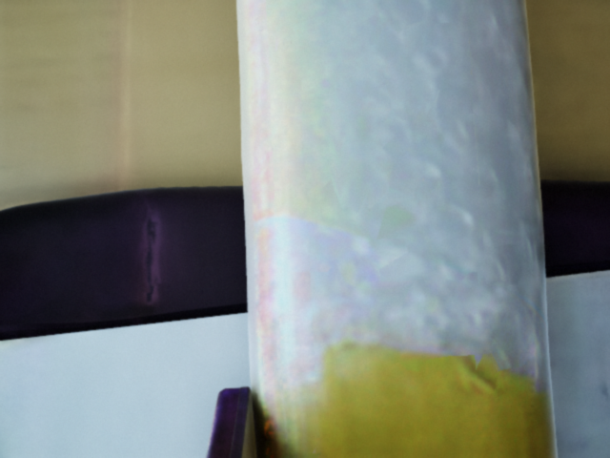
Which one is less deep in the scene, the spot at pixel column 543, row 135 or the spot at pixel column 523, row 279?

The spot at pixel column 523, row 279

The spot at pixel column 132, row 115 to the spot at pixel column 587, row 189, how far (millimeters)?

147 mm

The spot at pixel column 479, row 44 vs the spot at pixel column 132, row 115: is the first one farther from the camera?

No

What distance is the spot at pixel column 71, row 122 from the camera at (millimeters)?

232 mm

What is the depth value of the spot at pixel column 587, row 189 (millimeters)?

214 mm

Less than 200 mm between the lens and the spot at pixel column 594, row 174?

No

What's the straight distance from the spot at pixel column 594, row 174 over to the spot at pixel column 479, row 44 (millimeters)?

103 mm

